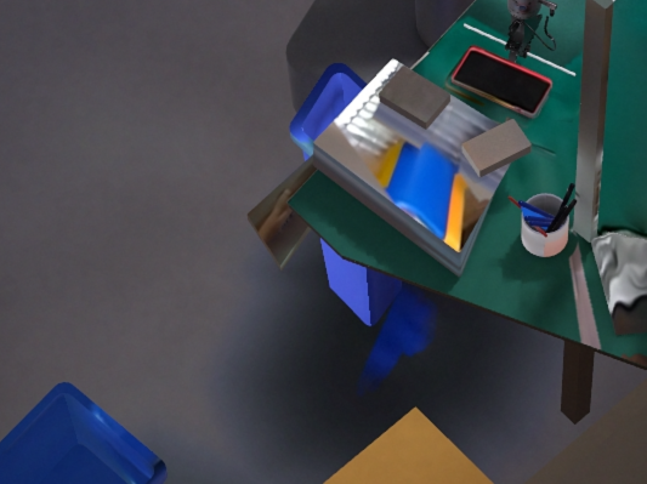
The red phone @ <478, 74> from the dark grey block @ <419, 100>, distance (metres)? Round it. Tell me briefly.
Estimated: 0.2 m.

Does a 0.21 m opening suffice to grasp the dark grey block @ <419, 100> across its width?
Yes

